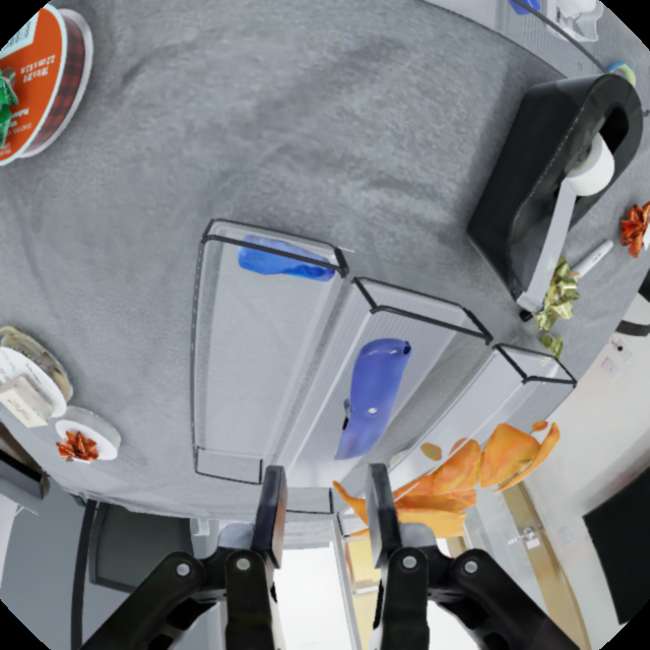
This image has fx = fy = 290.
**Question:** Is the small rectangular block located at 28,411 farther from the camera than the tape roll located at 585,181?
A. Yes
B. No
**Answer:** A.

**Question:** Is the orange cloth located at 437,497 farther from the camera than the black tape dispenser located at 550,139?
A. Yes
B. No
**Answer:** A.

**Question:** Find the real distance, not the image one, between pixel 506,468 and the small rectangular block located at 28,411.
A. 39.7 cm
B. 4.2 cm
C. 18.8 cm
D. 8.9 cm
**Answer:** A.

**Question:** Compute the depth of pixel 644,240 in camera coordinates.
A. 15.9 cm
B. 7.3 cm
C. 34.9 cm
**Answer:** A.

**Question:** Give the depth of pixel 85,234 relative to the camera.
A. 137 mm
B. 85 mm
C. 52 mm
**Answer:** A.

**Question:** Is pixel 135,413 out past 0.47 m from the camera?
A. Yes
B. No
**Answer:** B.

